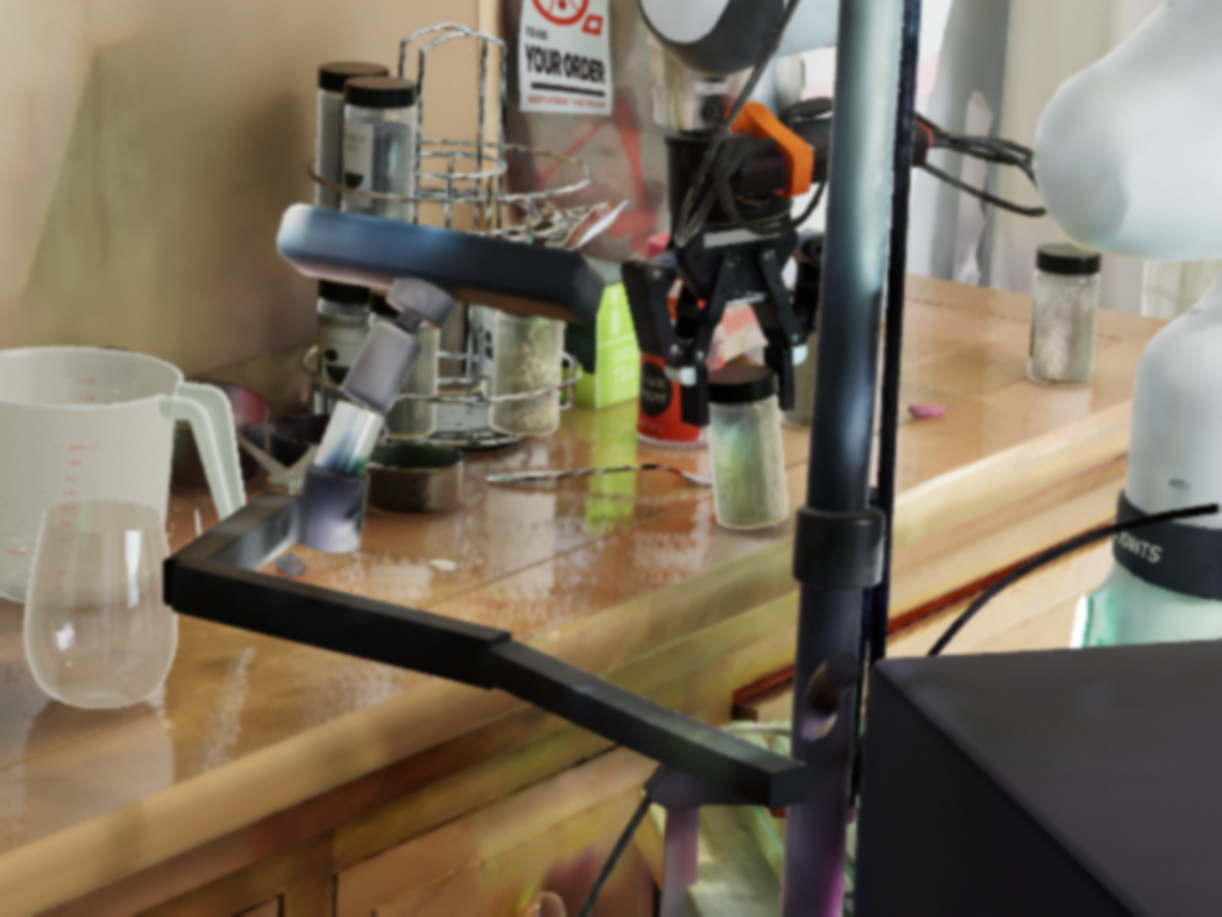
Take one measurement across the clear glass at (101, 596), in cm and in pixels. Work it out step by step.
Actual span ≈ 11.3 cm
Endpoints: (101, 499), (101, 708)
Span in the image = 708 − 499 = 209 px
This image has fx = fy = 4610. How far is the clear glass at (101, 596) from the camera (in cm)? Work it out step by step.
Depth = focal length × actual span ÷ span in the image = 4610 × 11.3 ÷ 209 = 249.2 cm
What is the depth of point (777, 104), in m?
2.662
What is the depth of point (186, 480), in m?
2.783
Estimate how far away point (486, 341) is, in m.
2.956
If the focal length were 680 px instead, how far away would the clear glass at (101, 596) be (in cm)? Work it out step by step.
Depth = focal length × actual span ÷ span in the image = 680 × 11.3 ÷ 209 = 36.8 cm
